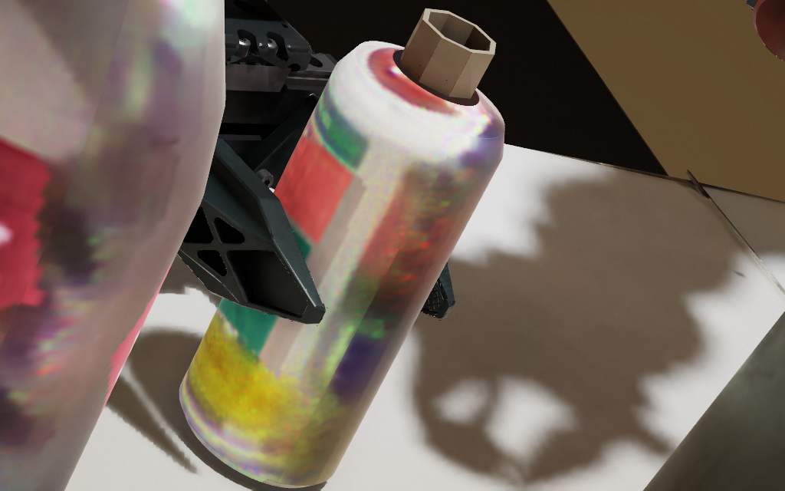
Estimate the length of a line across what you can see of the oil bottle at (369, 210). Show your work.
True size: about 12.6 cm
Edge pixels: (239, 471), (465, 19)
Size in pixels = sqrt((465 - 239)^2 + (471 - 19)^2) = 505 px
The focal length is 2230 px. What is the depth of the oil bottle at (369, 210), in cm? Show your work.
Distance = focal length * true size / size in pixels = 2230 * 12.6 / 505 = 55.6 cm
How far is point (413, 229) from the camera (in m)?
0.53
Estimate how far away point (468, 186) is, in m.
0.53
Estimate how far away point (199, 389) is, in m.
0.56
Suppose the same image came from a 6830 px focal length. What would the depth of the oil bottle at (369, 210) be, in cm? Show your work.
Distance = focal length * true size / size in pixels = 6830 * 12.6 / 505 = 170.4 cm
